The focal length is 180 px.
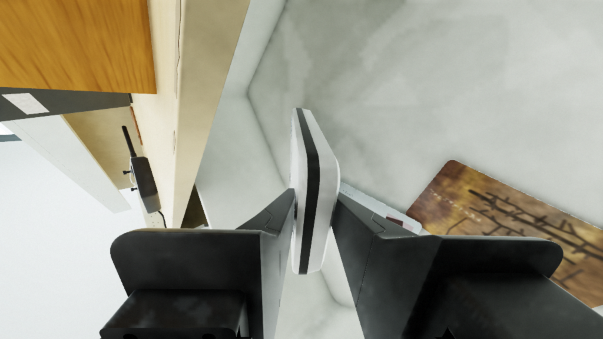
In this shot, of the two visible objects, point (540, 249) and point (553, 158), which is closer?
point (540, 249)

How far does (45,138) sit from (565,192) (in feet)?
3.048

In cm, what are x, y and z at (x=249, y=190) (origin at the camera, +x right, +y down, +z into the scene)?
(-6.7, 2.8, 23.0)

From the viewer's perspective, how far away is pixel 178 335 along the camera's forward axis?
33 mm

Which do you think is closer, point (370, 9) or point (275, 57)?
point (370, 9)

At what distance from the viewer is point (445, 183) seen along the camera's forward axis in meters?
0.119

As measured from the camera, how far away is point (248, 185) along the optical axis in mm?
232

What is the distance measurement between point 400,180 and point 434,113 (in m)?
0.053

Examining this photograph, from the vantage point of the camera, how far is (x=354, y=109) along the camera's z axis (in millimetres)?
157

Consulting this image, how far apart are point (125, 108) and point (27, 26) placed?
0.887m

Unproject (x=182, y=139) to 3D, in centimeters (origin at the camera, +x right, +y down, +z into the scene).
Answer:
(-6.3, -1.6, 9.5)

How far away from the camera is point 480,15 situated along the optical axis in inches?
3.69

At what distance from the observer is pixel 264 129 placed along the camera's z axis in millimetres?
272

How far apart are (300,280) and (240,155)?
0.179m

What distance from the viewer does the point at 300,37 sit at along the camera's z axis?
184 mm

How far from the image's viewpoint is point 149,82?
0.314 feet

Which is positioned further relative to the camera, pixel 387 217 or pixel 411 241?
pixel 387 217
